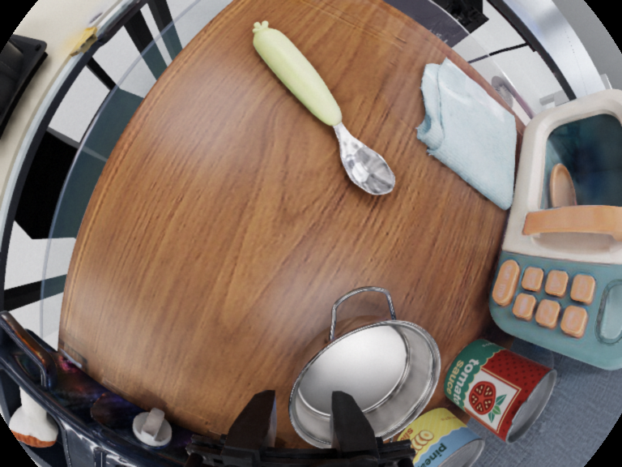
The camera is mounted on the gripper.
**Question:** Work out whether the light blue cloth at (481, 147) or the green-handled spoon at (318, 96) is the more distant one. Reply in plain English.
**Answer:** The light blue cloth is more distant.

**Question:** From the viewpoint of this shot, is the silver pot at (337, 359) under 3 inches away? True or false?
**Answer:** False

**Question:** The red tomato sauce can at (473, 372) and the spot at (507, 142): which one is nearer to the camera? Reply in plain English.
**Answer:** The red tomato sauce can at (473, 372) is closest.

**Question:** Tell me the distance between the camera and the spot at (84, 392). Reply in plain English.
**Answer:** Depth: 3.7 inches.

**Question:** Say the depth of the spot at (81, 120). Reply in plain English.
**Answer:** The spot at (81, 120) sits about 24.9 inches away.

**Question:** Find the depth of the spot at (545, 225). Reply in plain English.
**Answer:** It's 4.9 inches away.

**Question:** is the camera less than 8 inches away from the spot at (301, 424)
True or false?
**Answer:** True

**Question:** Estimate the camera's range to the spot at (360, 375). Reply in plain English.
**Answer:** Looks like 5.9 inches.

